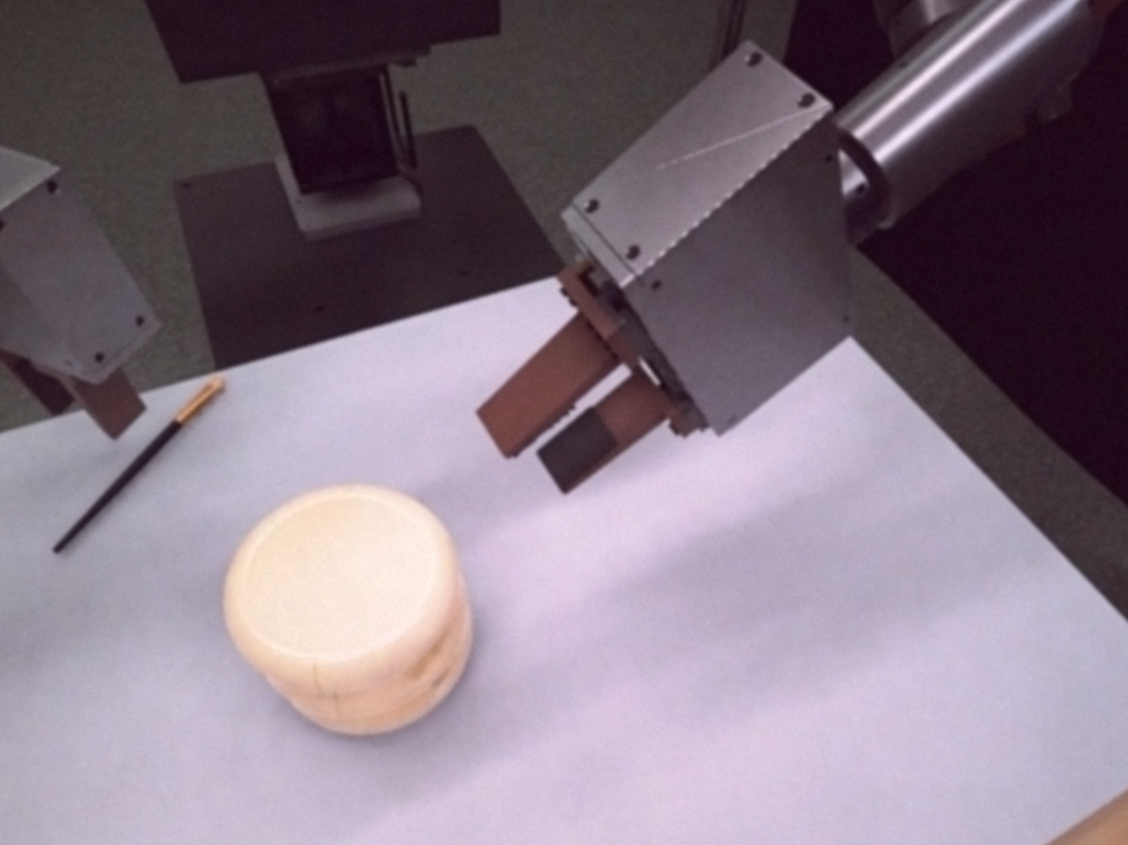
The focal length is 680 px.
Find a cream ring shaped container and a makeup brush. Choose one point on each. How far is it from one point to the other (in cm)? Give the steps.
Cream ring shaped container: at (325, 630), depth: about 29.0 cm
Makeup brush: at (180, 419), depth: about 45.9 cm
Offset across the image: about 19.9 cm
Depth offset = 45.9 - 29.0 = 16.9 cm
Straight-line distance = sqrt(offset across the image^2 + depth offset^2) = sqrt(19.9^2 + 16.9^2) = 26.1 cm
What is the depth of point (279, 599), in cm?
29.7
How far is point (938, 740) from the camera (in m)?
0.377
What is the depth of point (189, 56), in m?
0.555
